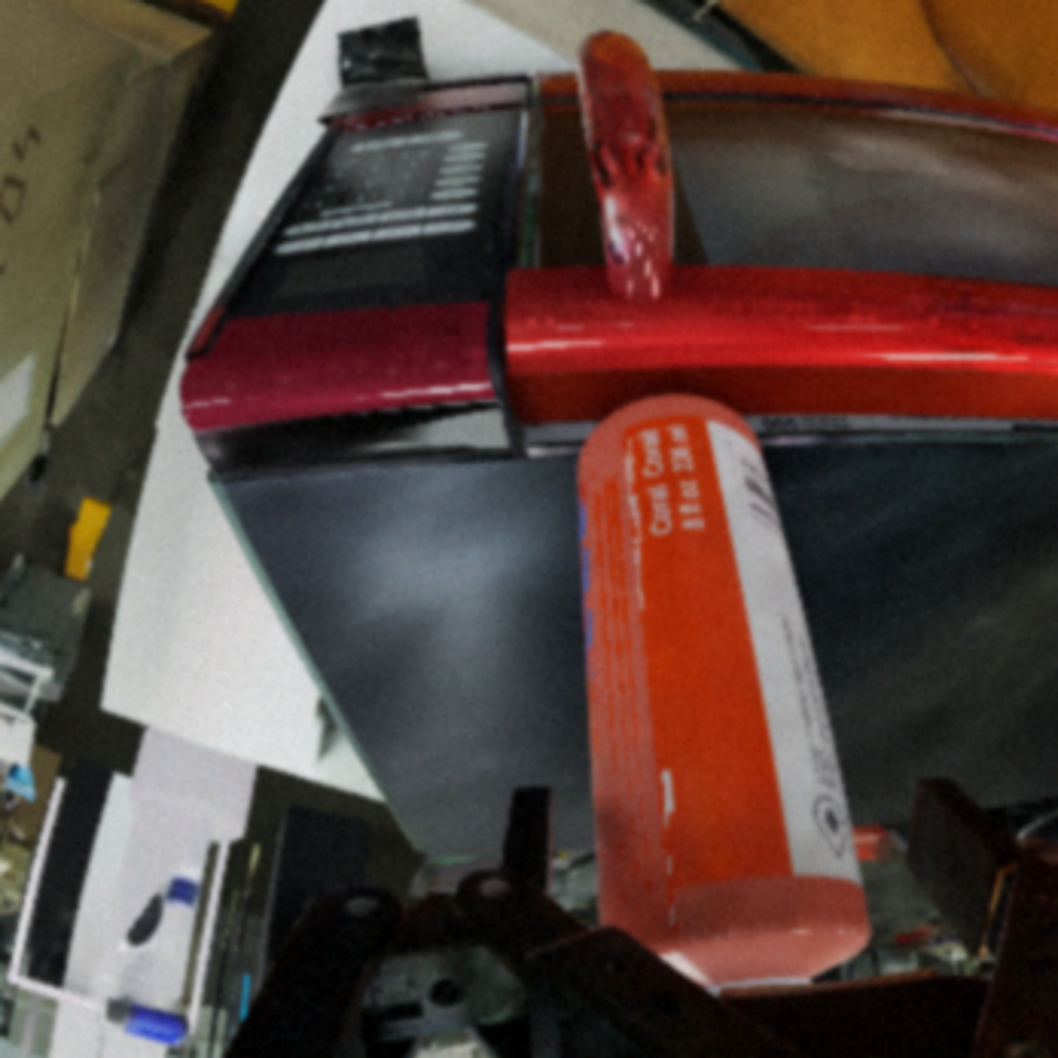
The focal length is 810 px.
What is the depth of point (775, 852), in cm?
12.8
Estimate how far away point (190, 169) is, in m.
1.34
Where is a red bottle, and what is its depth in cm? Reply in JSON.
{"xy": [711, 626], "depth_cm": 15.6}
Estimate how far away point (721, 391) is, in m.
0.21
